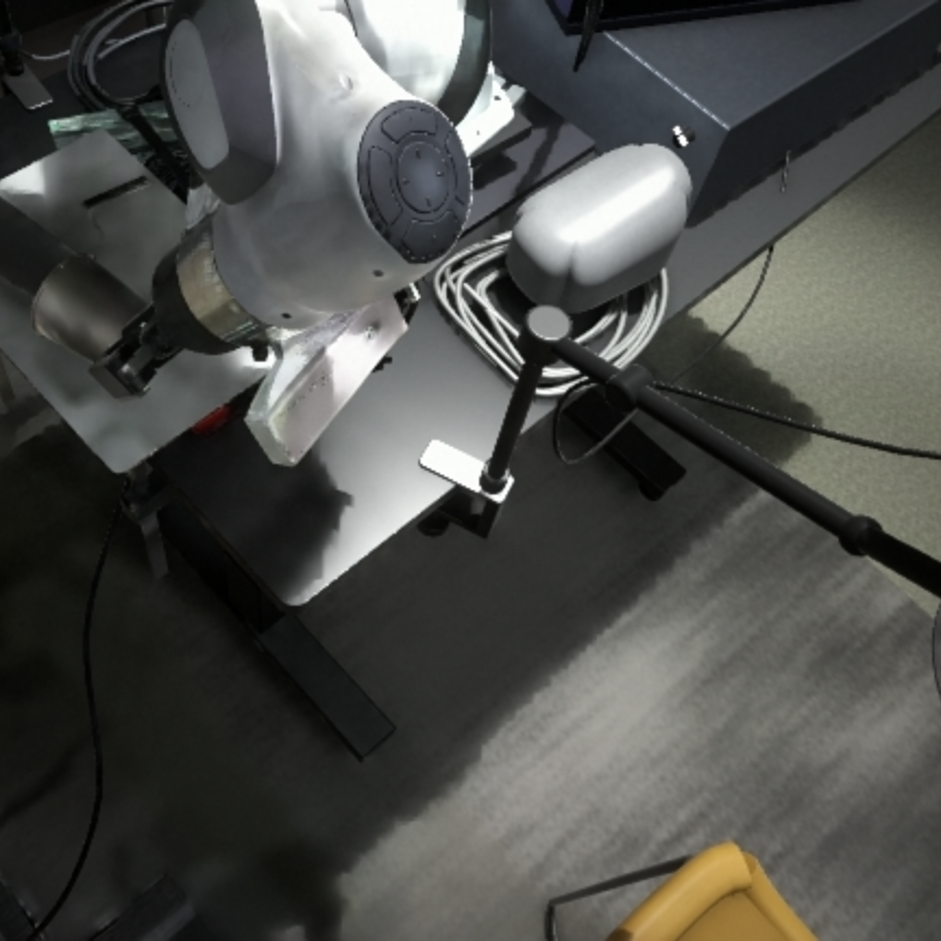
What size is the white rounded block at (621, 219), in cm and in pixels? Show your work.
Physical size ≈ 16.8 cm
Edge pixels: (511, 274), (690, 185)
Apparent size = sqrt((690 - 511)^2 + (274 - 185)^2) = 200 px
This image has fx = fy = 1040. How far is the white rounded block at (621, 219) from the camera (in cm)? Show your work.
Distance = focal length * physical size / apparent size = 1040 * 16.8 / 200 = 87.4 cm
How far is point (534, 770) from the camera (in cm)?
164.4
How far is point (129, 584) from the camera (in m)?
1.73
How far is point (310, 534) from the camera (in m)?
0.81
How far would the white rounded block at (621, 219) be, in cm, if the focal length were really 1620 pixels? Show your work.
Distance = focal length * physical size / apparent size = 1620 * 16.8 / 200 = 136.1 cm
